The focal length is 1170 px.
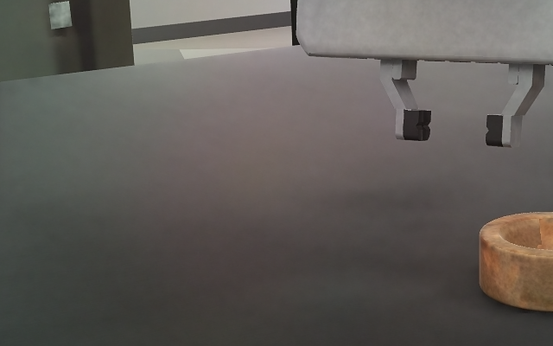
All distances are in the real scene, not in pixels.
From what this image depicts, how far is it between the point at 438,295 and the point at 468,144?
0.344 m

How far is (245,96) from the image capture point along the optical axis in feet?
3.930

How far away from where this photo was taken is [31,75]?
1472 mm

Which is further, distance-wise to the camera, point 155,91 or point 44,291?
point 155,91

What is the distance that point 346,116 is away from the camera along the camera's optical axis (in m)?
1.086

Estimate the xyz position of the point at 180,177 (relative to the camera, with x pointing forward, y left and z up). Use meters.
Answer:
(0.901, 0.074, -0.004)

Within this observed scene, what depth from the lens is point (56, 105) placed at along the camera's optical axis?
1193 millimetres

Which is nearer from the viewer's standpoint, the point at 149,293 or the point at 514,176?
the point at 149,293

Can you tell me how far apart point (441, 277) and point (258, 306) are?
0.109 m

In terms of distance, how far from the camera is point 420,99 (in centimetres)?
114.7

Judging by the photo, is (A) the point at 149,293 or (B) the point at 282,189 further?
(B) the point at 282,189

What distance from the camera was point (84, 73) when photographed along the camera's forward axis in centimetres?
137.5

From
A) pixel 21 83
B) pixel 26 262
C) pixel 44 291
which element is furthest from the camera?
pixel 21 83

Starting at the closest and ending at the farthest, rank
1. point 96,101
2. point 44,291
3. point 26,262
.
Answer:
point 44,291 → point 26,262 → point 96,101

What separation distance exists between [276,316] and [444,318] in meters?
0.089

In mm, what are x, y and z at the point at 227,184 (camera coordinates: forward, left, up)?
(876, 37, -9)

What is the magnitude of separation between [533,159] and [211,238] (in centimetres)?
29.1

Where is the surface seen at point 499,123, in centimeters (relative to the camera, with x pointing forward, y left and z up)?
(64.6, -12.3, 2.7)

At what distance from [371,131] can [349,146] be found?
0.054 m

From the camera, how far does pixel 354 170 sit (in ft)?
2.947

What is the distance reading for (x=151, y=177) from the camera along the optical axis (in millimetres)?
904

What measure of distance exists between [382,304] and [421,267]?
0.061 m

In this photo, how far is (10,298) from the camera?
66.3 cm
